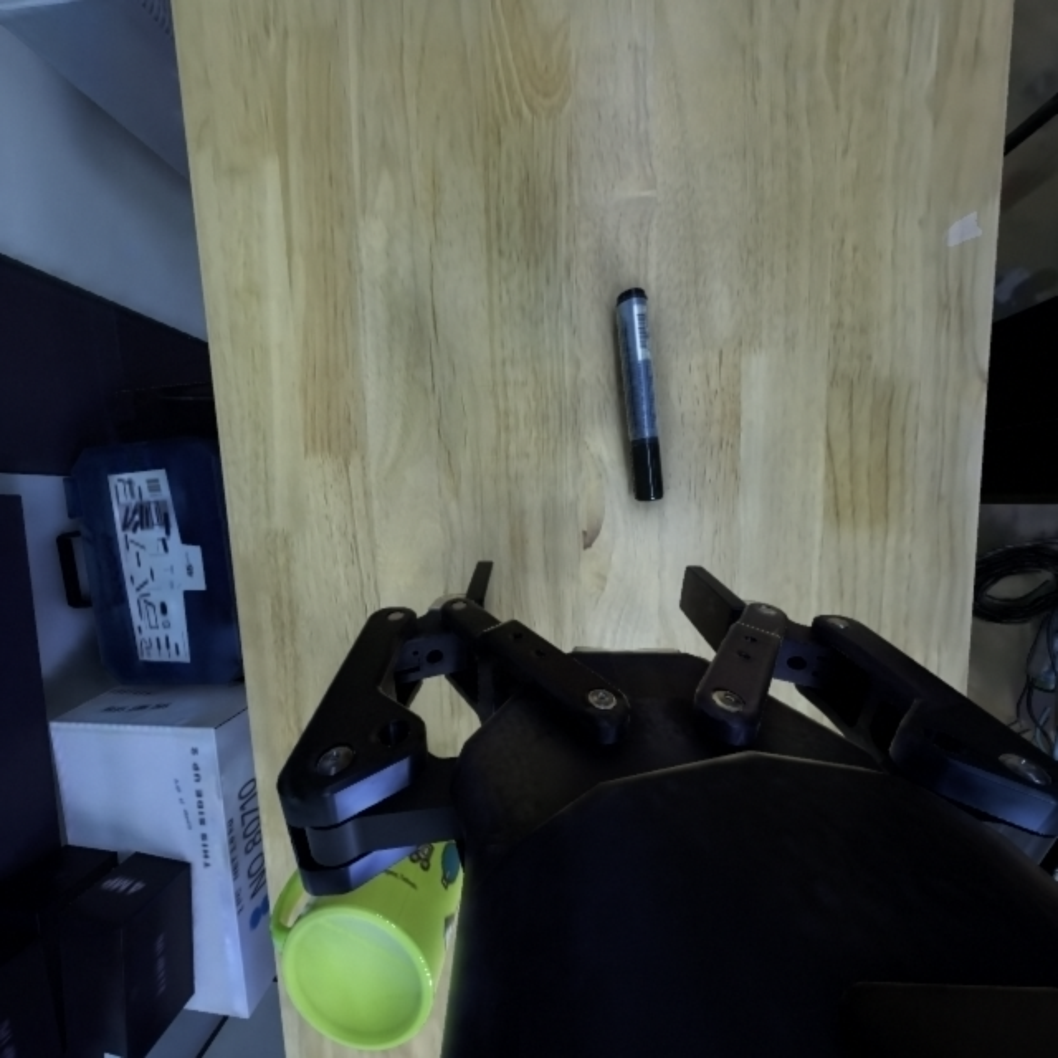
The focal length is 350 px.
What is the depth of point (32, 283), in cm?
54.1
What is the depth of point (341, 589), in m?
0.269
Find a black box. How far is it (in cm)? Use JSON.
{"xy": [138, 959], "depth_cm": 42.5}
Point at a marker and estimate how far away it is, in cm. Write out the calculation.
Pixel: (633, 331)
Edges: (630, 289), (643, 442)
Size in pixels = sqrt((643 - 630)^2 + (442 - 289)^2) = 154 px
Real size: about 9.0 cm
Distance = focal length * real size / size in pixels = 350 * 9.0 / 154 = 20.5 cm
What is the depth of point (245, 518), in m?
0.273
